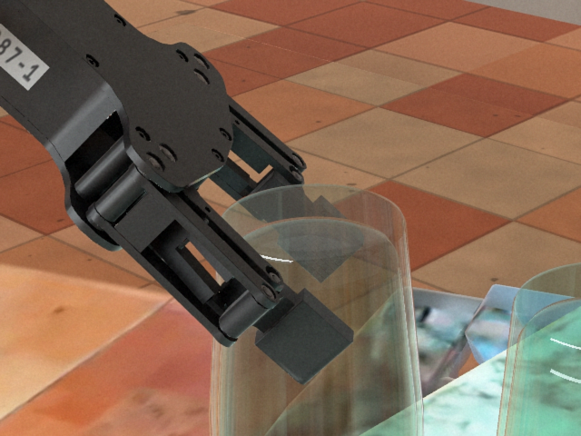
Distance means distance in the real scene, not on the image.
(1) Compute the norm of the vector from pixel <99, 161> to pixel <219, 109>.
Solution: around 58 mm
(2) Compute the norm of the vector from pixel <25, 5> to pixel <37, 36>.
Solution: around 8 mm
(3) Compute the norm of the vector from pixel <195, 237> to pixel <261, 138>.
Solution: around 86 mm
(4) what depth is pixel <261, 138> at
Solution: around 453 mm
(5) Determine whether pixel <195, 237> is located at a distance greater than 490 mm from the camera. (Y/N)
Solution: N
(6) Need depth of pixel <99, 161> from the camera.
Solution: around 380 mm
